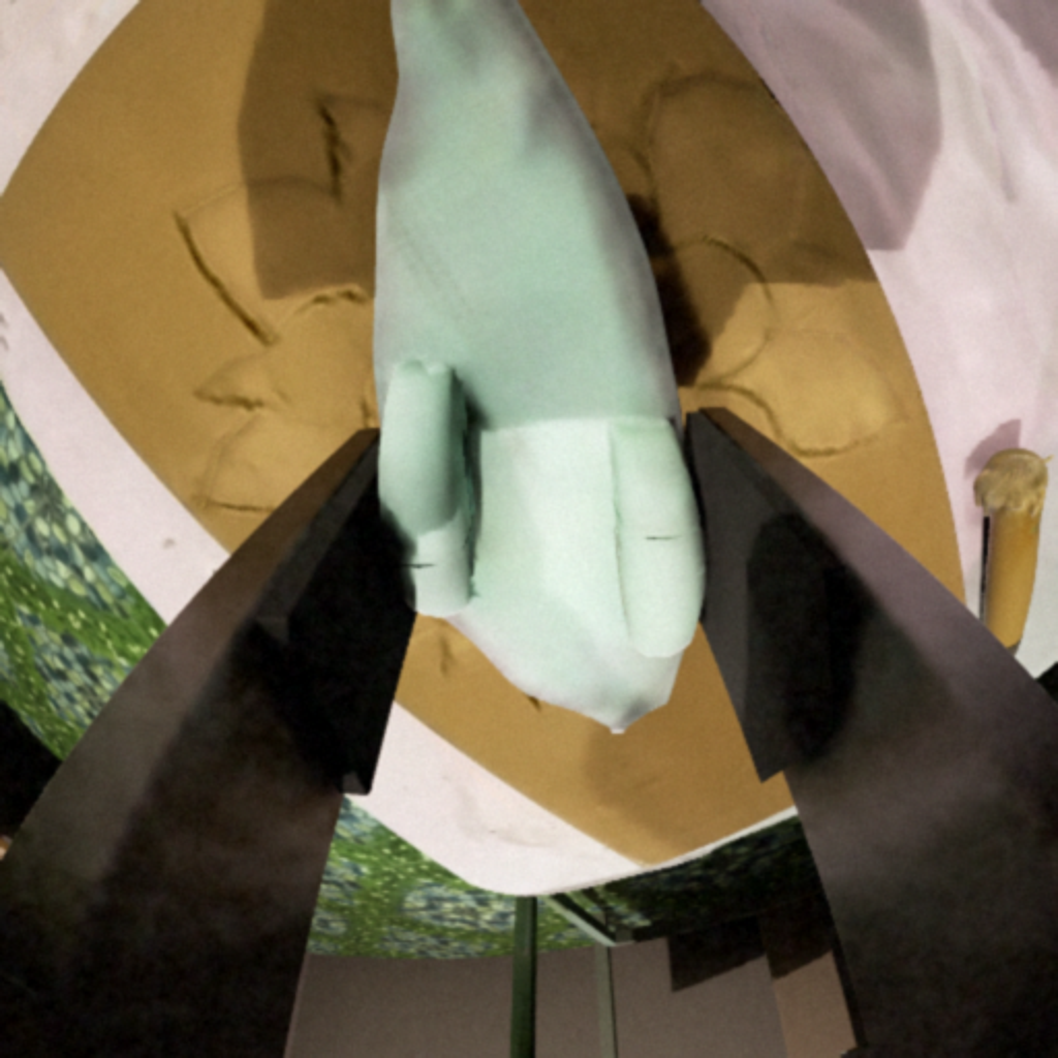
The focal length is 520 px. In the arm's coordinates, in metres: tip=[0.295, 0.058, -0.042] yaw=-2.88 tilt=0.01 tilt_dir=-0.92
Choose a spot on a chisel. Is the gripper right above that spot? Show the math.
Chisel: pixel (1015, 503)
Where the gripper would land: (541, 415)
Error right in the image ≈ 0.149 m
Error up in the image ≈ -0.026 m
Image right, in the arm's axes = (cos(yaw), sin(yaw)) = (cos(-2.88), sin(-2.88)) = (-0.966, -0.259)
Image up, in the arm's axes = (-sin(yaw), cos(yaw)) = (0.259, -0.966)
Move = error right * image right + error up * image up = 0.149 * (-0.966, -0.259) + (-0.026) * (0.259, -0.966) = (-0.151, -0.013) m
Target = tip + move = (0.295, 0.058) + (-0.151, -0.013) = (0.144, 0.045) m
Distance to move = sqrt((-0.151)^2 + (-0.013)^2) = 0.152 m
Lined up (within 0.02 m)? 0.152 >= 0.02, so no
